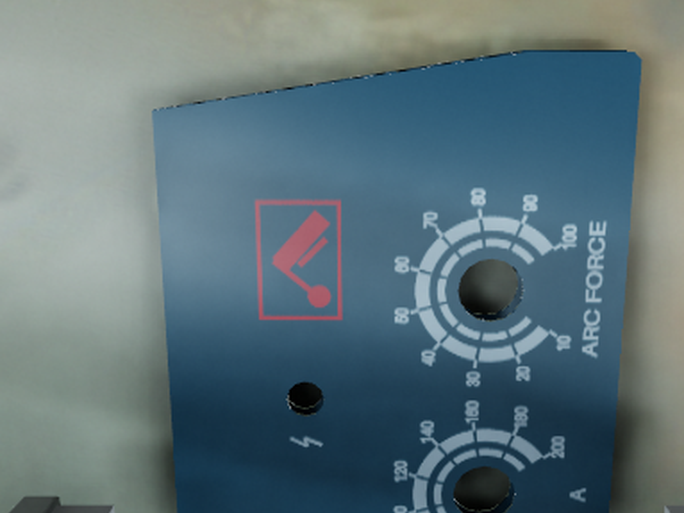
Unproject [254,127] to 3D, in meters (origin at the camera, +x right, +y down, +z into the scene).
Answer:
(-0.011, -0.017, 0.102)

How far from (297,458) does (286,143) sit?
44mm

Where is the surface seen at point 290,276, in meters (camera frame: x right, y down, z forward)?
(-0.007, 0.003, 0.107)

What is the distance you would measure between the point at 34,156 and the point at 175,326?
30mm

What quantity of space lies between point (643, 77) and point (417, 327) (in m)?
0.045

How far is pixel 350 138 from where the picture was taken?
0.102m

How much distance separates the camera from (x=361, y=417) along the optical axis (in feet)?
0.366

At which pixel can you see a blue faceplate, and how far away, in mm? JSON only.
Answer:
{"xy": [279, 265], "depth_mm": 107}

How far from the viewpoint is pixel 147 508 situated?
12.3 cm

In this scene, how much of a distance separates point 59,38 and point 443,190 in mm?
54

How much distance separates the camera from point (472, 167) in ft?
0.335

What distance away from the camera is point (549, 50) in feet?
0.327

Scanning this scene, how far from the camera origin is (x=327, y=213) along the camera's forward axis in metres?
0.105

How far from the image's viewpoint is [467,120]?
10.1 centimetres

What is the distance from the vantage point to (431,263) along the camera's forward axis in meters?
0.106
